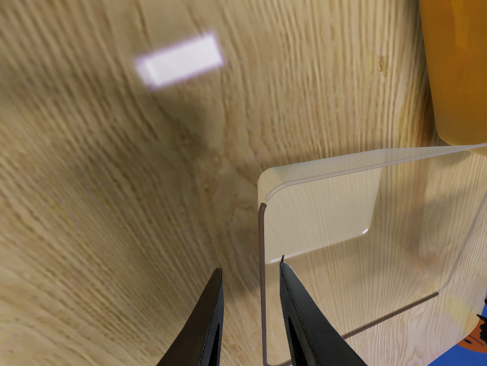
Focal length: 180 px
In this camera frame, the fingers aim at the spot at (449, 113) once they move up.
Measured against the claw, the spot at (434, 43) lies right.
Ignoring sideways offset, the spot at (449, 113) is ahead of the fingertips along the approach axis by 0.067 m.
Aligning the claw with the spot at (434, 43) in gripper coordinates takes 0.112 m to the right and 0.111 m up.
